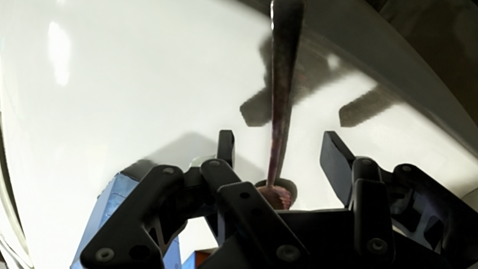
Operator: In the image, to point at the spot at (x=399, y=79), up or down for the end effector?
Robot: Up, in the camera frame.
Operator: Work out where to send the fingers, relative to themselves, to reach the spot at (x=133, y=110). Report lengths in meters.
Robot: The spot at (x=133, y=110) is 0.082 m left, 0.020 m up and 0.007 m forward.
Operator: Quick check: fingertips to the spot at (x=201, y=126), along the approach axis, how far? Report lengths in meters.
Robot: 0.011 m from the fingertips.
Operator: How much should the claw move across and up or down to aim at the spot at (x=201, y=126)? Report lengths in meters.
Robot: Roughly 0.043 m left and 0.007 m up.
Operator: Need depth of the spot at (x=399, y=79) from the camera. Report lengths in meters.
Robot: That's 0.195 m.
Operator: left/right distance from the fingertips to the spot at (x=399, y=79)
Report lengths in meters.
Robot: Should be 0.096 m right.
